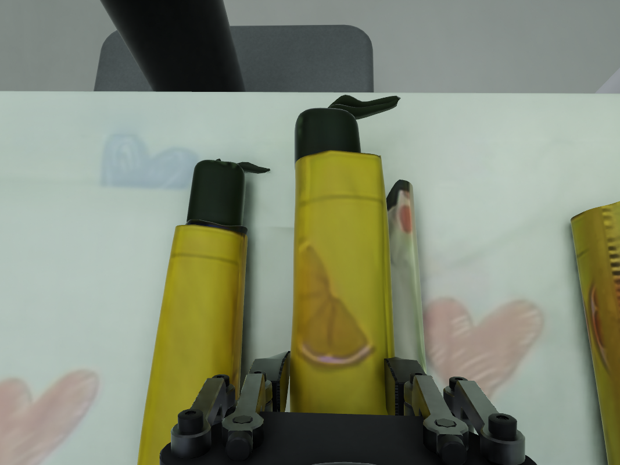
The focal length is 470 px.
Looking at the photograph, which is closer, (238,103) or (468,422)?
(468,422)

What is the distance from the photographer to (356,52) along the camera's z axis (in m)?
0.94

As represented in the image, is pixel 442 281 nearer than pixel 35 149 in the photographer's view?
Yes

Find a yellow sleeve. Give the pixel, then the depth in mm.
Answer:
[333,300], 211 mm

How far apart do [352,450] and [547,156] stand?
0.30m

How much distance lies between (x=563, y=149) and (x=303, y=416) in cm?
30.6

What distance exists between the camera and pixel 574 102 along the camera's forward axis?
1.189 feet

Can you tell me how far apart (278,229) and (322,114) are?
0.11m

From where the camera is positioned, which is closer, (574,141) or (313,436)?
(313,436)

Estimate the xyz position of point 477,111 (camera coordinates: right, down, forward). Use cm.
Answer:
(12.7, -9.2, 36.2)

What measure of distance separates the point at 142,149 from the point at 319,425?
28.7 cm

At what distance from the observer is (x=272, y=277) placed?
328mm

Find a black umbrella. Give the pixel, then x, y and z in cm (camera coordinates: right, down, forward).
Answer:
(219, 199), at (-6.0, -2.2, 31.0)

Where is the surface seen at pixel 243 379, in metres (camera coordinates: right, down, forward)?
(-0.044, 0.097, 0.309)

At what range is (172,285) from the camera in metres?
0.28

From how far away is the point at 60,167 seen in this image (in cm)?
35.6

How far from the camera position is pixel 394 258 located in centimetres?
28.3

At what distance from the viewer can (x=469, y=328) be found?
12.42 inches

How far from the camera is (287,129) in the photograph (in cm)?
36.1
